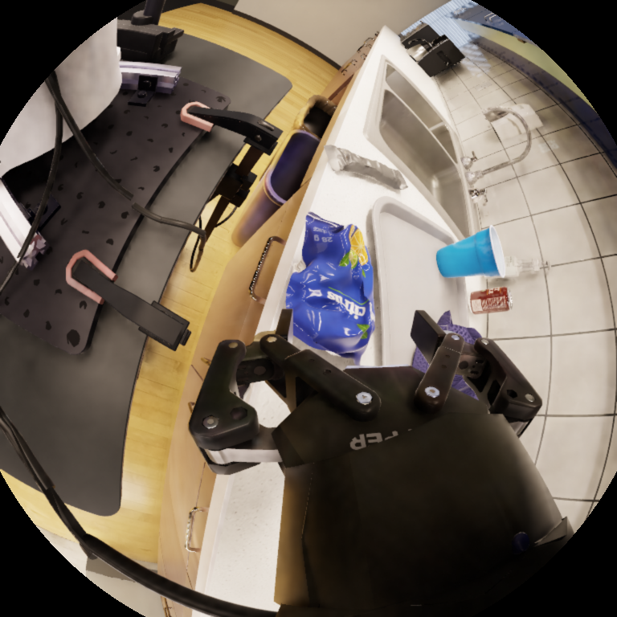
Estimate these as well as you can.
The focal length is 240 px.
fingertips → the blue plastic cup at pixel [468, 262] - 30 centimetres.
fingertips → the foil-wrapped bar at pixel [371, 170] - 25 centimetres.
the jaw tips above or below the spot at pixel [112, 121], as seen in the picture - Below.
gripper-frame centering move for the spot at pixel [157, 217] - Left 15 centimetres and up 8 centimetres.
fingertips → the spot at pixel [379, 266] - 13 centimetres.
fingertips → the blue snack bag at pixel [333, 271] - 4 centimetres.
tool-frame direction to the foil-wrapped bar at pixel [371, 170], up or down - Up.
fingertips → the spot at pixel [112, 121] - 29 centimetres.
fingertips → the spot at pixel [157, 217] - 17 centimetres.
